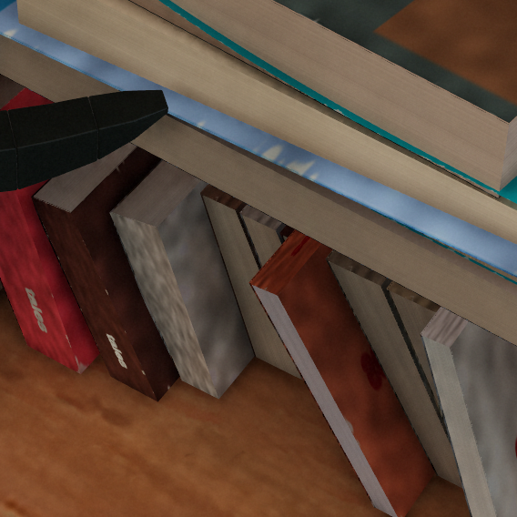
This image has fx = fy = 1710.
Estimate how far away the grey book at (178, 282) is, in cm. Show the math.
Physical size ≈ 4.6 cm
Opposite edges: (143, 297), (224, 265)
Size in the image = √((224 - 143)² + (297 - 265)²) = 87 px
Depth = focal length · physical size / size in the image = 1710 · 4.6 / 87 = 90.4 cm
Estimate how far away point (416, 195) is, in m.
0.52
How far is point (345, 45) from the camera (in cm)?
49.7
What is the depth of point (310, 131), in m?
0.53
